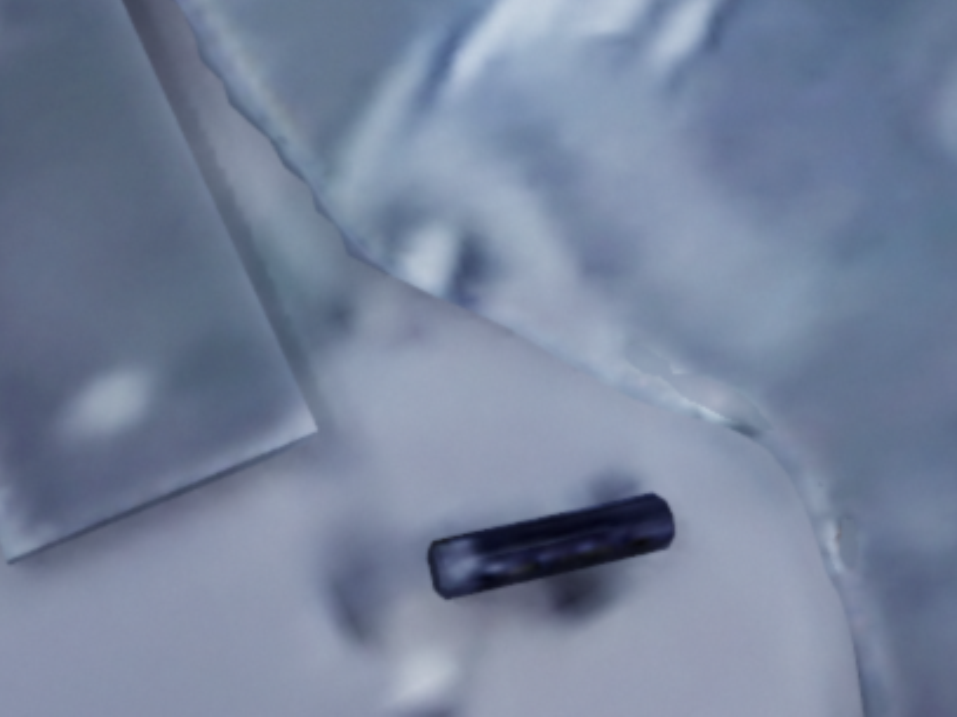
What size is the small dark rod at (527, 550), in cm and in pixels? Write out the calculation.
Real size ~ 2.4 cm
Edges: (430, 572), (674, 518)
Size in the image = sqrt((674 - 430)**2 + (572 - 518)**2) = 250 px
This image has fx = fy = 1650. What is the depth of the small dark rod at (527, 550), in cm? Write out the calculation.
Distance from the camera = focal length * real size / size in the image = 1650 * 2.4 / 250 = 15.8 cm
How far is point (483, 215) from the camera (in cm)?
16.8
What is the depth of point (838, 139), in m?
0.177
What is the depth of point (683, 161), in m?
0.174
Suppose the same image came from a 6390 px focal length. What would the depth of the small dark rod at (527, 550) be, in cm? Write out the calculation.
Distance from the camera = focal length * real size / size in the image = 6390 * 2.4 / 250 = 61.3 cm
